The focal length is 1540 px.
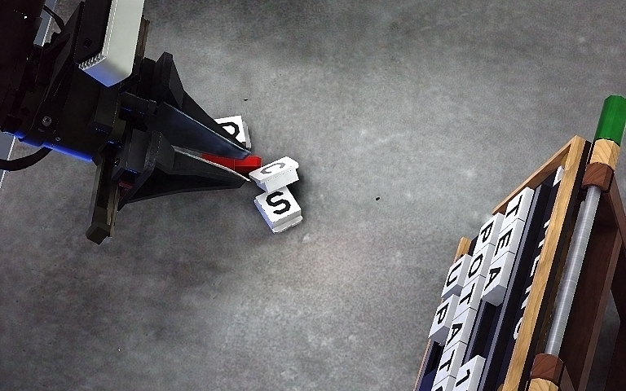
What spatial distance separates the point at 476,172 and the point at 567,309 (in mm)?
270

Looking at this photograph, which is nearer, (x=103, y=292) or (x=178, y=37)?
(x=103, y=292)

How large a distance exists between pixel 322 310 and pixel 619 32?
1.024 feet

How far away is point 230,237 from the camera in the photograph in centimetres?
101.4

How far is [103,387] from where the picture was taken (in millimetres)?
957

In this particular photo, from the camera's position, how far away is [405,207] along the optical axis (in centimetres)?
102.8

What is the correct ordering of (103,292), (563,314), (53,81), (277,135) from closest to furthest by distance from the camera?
1. (563,314)
2. (53,81)
3. (103,292)
4. (277,135)

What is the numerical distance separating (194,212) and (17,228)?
0.12m

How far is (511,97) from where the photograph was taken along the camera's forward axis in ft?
3.53

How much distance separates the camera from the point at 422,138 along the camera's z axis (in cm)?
105.8

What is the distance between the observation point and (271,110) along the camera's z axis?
1.07 m

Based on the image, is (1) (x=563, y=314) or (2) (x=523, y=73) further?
(2) (x=523, y=73)

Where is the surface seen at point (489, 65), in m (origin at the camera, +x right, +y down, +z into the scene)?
(0.125, -0.092, 1.091)

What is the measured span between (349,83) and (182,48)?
0.12m

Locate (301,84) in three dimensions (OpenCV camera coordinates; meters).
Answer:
(-0.008, -0.078, 1.080)

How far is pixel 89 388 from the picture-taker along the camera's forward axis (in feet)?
3.14

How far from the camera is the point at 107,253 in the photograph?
3.303 feet

